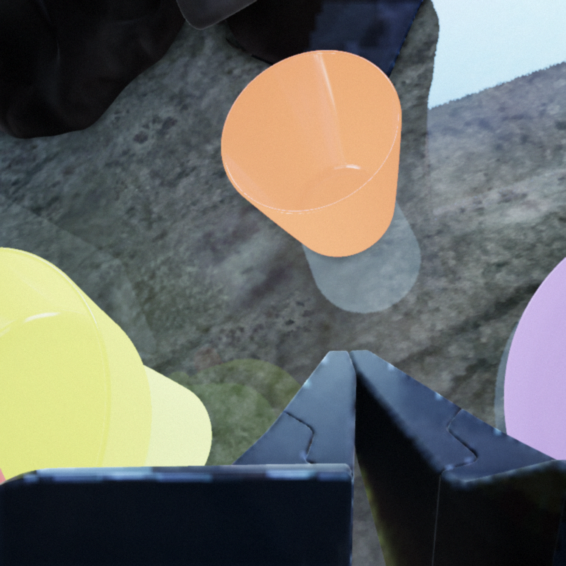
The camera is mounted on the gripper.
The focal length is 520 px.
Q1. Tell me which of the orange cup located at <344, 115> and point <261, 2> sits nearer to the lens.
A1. The orange cup located at <344, 115>.

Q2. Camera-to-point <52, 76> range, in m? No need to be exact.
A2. 0.37m.

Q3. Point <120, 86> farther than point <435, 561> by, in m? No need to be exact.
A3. 0.31m.

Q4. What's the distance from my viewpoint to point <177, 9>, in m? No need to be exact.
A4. 0.36m.

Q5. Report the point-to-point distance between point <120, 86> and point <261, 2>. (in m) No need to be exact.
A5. 0.11m.

